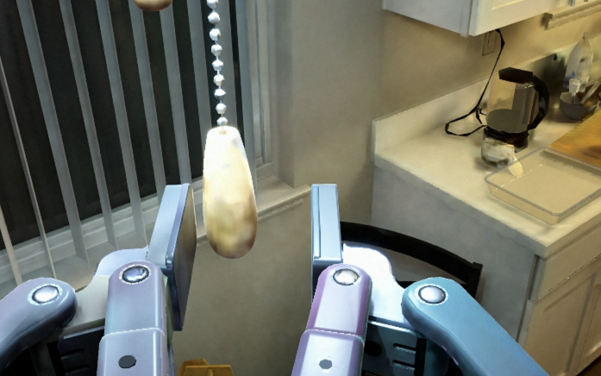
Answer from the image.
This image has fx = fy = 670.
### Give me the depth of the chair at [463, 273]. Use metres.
1.73

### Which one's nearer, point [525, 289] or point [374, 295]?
point [374, 295]

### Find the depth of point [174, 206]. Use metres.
0.18

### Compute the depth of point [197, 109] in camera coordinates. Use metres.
1.83

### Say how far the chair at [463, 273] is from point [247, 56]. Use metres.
0.78

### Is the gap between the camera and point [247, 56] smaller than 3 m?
Yes.

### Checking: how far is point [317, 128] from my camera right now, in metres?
1.95

